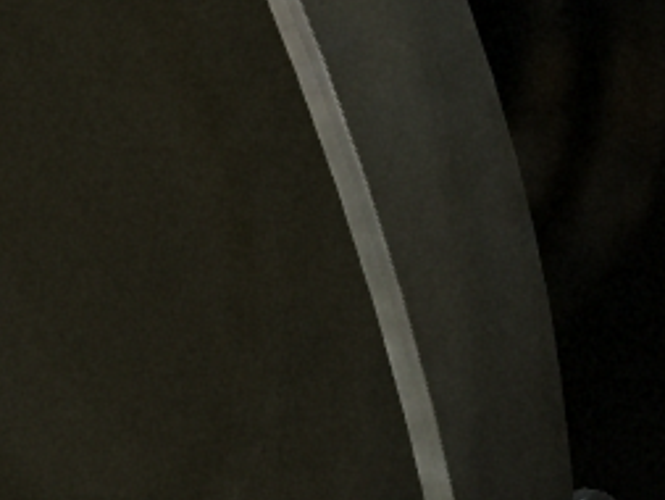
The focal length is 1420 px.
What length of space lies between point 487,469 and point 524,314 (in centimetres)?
1.4

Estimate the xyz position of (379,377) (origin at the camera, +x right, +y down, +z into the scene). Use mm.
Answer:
(6, 15, 165)

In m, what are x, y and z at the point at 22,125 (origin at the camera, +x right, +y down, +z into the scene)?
(-0.042, -0.017, 0.194)

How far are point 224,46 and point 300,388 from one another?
0.143ft

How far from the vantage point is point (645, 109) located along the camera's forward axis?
0.206m

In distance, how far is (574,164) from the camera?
212mm

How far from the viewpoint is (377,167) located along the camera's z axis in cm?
7.5

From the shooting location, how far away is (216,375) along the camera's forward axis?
0.614 feet

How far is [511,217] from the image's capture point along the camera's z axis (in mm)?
95

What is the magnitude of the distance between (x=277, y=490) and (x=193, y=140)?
0.048 meters

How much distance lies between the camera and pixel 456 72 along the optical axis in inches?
3.52

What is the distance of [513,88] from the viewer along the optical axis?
20.7 centimetres

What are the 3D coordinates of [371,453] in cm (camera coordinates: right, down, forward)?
(0.5, 2.4, 17.0)

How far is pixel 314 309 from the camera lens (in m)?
0.171

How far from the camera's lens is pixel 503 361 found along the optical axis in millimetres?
87
